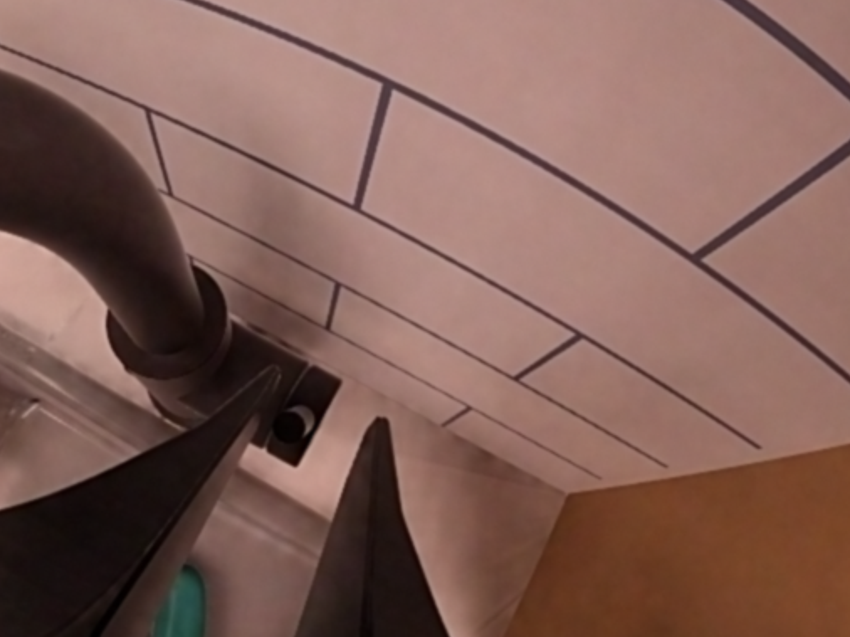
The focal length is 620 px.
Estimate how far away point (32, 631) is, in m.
0.041
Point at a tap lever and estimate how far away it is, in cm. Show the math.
Pixel: (320, 394)
Opposite edges: (278, 458), (326, 371)
Apparent size = √((326 − 278)² + (458 − 371)²) = 99 px
Physical size ≈ 2.8 cm
Depth = focal length × physical size / apparent size = 620 × 2.8 / 99 = 17.5 cm
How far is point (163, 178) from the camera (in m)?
0.141
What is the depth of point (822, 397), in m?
0.090
